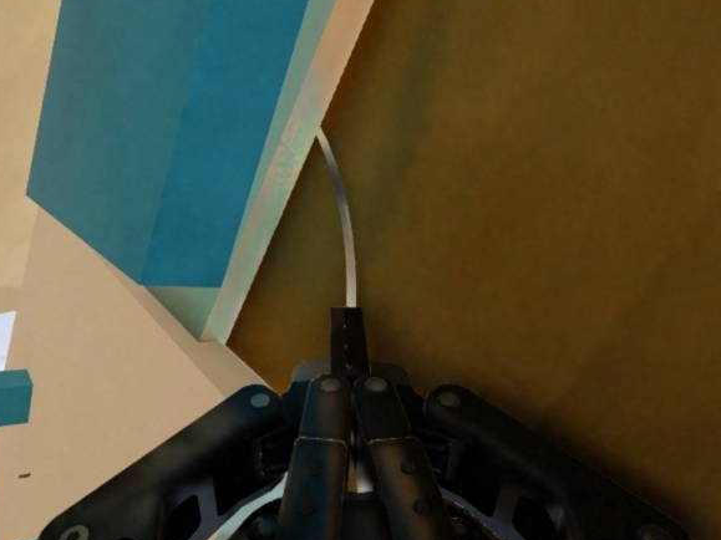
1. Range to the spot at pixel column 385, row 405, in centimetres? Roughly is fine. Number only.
13
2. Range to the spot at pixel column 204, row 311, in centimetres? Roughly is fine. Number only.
23
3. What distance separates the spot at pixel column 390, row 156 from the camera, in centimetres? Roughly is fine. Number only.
18
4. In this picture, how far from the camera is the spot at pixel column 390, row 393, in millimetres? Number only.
129
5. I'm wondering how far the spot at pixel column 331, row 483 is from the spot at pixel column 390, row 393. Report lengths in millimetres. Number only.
34
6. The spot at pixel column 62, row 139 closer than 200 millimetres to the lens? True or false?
false
